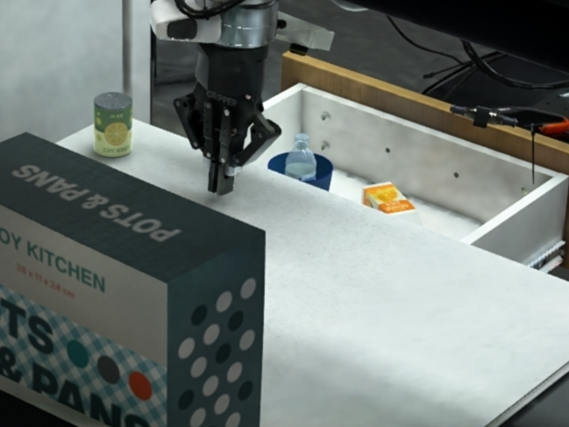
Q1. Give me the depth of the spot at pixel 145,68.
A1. Approximately 2.84 meters.

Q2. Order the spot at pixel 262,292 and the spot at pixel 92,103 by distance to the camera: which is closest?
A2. Going with the spot at pixel 262,292.

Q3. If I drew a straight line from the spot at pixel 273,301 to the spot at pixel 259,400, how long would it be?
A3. 0.30 meters

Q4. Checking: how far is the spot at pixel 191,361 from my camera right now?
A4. Estimated at 1.93 meters.

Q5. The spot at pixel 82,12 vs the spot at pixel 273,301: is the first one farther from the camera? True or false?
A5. true

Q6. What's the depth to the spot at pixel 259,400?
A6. Roughly 2.03 meters from the viewpoint.

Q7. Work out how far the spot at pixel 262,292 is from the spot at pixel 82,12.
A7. Roughly 0.81 meters in a straight line.

